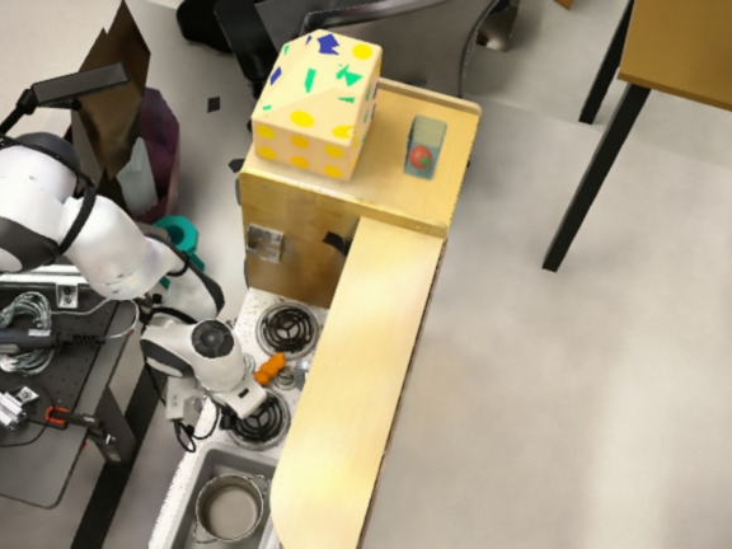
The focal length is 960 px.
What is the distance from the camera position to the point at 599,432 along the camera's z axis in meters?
2.596

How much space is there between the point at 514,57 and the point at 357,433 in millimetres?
1984

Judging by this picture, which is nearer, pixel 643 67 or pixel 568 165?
pixel 643 67

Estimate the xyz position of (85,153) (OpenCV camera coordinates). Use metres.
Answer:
(-0.686, -0.297, 2.362)

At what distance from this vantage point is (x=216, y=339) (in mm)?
1600

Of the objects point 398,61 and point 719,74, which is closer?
point 719,74

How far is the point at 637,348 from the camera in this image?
271.9 cm

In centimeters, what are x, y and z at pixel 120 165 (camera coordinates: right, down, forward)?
(-57.4, -25.4, 225.2)

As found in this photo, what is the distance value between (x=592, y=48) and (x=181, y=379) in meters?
2.070

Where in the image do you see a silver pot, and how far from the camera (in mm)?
(237, 496), 1955 mm

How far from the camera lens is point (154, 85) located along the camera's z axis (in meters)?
3.032

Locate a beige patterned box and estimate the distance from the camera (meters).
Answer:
[332,102], 1.599 meters

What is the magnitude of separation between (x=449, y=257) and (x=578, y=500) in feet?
2.556

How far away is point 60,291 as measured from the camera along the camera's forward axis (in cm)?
188.6

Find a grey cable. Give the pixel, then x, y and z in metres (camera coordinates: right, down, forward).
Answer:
(43, 319), at (-0.616, 0.086, 1.849)

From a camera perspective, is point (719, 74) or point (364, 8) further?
point (719, 74)

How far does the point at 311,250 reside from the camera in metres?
1.877

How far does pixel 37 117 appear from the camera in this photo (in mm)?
2949

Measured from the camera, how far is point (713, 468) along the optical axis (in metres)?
2.570

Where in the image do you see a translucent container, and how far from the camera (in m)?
(425, 140), 1.719 m

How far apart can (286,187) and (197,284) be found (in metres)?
0.230
